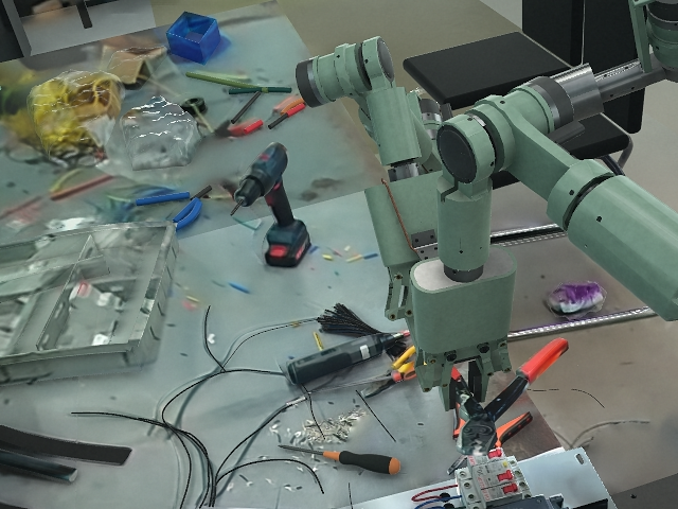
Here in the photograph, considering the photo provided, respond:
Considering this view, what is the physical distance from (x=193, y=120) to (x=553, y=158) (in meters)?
1.546

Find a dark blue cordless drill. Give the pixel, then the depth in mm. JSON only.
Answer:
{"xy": [281, 245], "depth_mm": 1491}

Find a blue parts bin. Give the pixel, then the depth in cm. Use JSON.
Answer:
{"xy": [198, 49], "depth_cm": 241.1}

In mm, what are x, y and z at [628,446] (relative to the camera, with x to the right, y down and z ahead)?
(677, 450, 1835)

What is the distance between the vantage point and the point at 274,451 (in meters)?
1.141

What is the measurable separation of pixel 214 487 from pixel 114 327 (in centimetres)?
44.6

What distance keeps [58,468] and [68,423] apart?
0.112 m

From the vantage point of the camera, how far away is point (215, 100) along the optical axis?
2209 mm

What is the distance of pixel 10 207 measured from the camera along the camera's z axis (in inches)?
73.56

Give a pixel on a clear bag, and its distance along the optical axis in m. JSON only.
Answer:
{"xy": [147, 136], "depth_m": 1.965}

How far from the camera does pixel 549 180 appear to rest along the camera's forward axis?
1.999ft

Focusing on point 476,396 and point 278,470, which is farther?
point 278,470

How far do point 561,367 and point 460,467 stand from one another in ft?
3.560

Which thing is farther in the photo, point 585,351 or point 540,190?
point 585,351

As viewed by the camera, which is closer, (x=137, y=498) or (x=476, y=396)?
(x=476, y=396)

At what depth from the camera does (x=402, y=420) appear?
45.41 inches

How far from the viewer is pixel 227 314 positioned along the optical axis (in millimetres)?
1416

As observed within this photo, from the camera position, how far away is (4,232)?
5.818 ft

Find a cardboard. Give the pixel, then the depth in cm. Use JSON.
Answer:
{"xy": [129, 72], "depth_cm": 241.3}

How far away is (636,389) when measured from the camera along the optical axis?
1.972 metres

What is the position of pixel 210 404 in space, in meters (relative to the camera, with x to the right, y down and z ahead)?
(-0.203, 0.236, 1.237)
